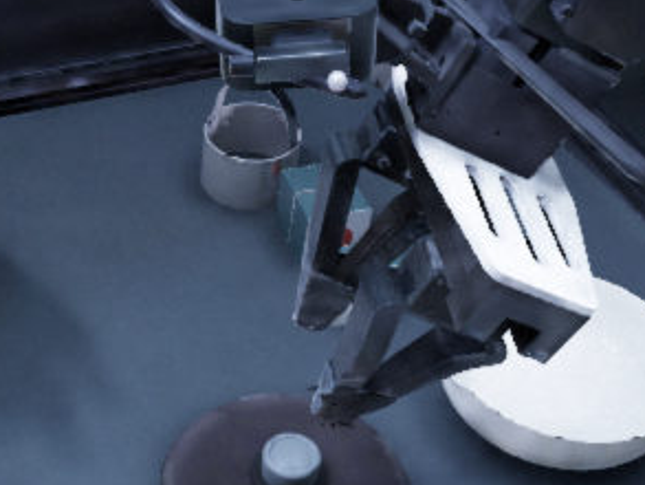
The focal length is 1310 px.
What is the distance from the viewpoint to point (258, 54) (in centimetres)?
38.1

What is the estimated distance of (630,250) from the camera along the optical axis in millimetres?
752

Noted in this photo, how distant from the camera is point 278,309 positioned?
68.1 cm

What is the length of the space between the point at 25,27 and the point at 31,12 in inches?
0.42

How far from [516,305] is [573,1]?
0.090m

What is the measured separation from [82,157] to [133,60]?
0.289 ft

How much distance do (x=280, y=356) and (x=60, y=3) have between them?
10.69 inches

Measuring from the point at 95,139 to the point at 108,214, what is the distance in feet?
0.230

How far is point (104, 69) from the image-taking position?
797 mm

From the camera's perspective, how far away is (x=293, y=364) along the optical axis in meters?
0.652

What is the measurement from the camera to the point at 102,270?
68.7cm

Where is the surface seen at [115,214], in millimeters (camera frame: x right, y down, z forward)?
(-115, -16, 723)

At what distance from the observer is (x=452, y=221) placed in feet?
1.415

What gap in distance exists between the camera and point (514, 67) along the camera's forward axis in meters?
0.411

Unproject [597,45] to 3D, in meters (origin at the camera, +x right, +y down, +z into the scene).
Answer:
(0.081, -0.058, 0.405)

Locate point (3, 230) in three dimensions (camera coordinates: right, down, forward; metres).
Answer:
(-0.174, -0.007, 0.702)

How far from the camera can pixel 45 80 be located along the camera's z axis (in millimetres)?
781
